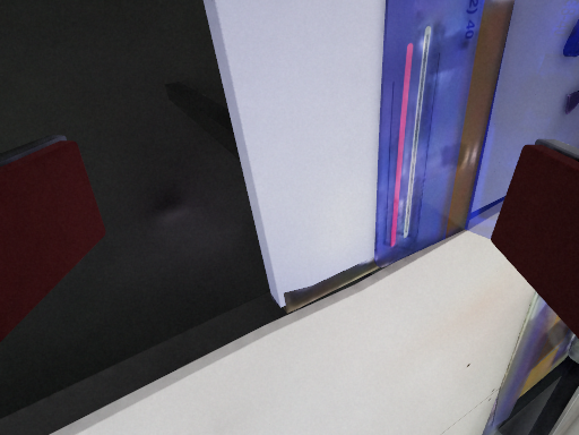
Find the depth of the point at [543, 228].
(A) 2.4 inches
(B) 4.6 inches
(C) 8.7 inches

(A)

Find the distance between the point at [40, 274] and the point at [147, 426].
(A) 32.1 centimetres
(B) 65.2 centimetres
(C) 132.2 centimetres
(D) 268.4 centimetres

(A)

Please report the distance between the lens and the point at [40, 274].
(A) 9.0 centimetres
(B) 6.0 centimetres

(B)

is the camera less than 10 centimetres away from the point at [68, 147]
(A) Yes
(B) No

(A)

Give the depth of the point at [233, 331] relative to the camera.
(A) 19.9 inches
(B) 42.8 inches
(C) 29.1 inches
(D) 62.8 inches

(B)

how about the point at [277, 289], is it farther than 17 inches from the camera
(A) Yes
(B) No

(B)

